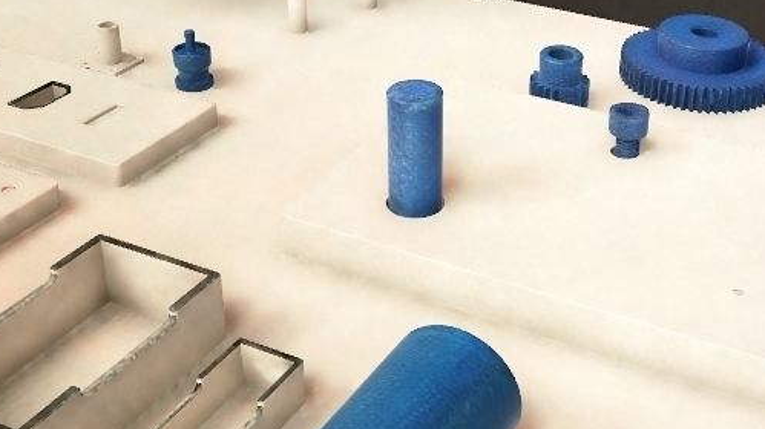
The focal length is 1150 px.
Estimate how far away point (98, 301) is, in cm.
30.2
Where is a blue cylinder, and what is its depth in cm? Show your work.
Position in the image: (422, 98)
Opposite edges: (414, 80), (414, 217)
Size in the image = 217 - 80 = 137 px
Physical size ≈ 3.9 cm
Depth = focal length · physical size / size in the image = 1150 · 3.9 / 137 = 32.7 cm
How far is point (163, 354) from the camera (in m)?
0.271
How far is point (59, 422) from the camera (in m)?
0.242
